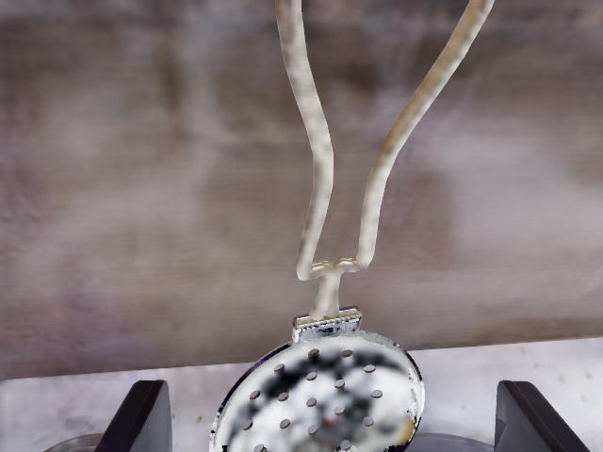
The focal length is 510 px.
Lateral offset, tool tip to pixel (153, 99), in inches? 1.6 in to the left to line up with pixel (153, 99).
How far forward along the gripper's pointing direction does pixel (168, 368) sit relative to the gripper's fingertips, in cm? Pixel (168, 368) is 7.4 cm ahead.
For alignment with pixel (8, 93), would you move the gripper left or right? The answer is left.
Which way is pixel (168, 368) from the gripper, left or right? Left for pixel (168, 368).
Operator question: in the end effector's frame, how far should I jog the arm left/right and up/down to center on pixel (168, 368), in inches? The in-plane displacement from the gripper axis to pixel (168, 368) amounts to 2.2 in to the left and 1.2 in down.
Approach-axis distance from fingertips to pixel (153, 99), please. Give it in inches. About 0.7 in, forward only.
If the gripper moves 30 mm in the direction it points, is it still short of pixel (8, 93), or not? No
